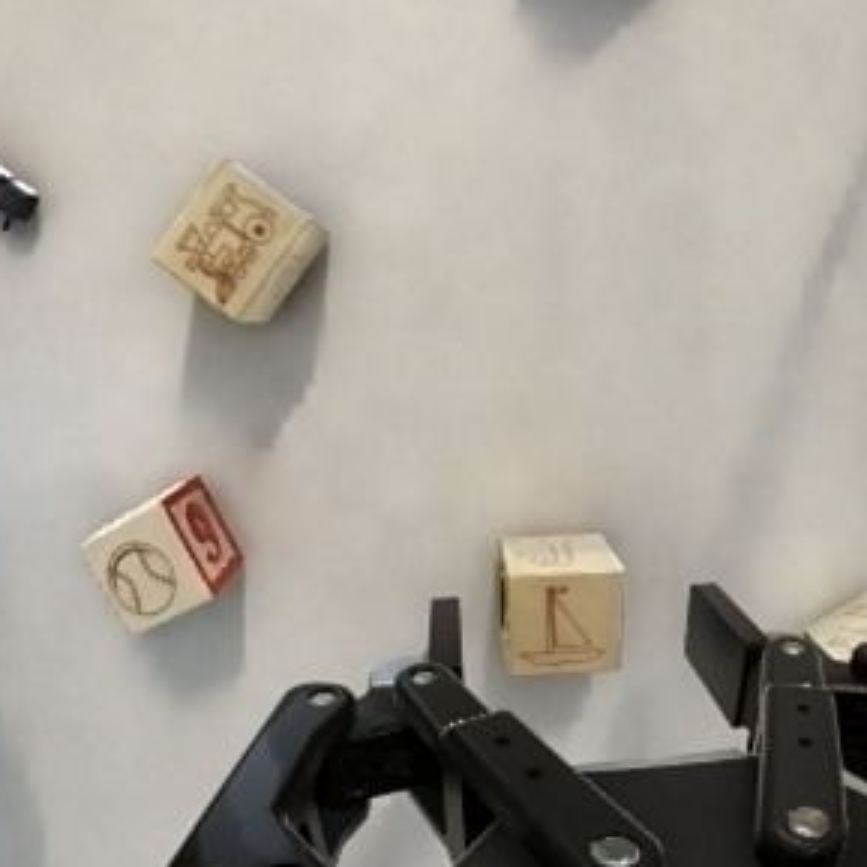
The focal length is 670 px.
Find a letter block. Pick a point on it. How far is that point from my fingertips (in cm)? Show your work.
Where the fingertips would meet: at (573, 619), depth ~ 17.3 cm
Letter block: at (556, 589), depth ~ 16.8 cm
Ahead = object depth - fingertip depth = 16.8 - 17.3 = -0.5 cm
Right of the fingertips ~ -0.5 cm
Down from the fingertips ~ -0.8 cm
Distance = sqrt(ahead**2 + right**2 + down**2) = sqrt((-0.5)**2 + (-0.5)**2 + (-0.8)**2) = 1.1 cm
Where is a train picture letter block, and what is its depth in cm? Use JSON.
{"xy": [223, 262], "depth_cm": 14.1}
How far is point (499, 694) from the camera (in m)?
0.211
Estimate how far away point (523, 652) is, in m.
0.173
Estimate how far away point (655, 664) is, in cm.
21.1
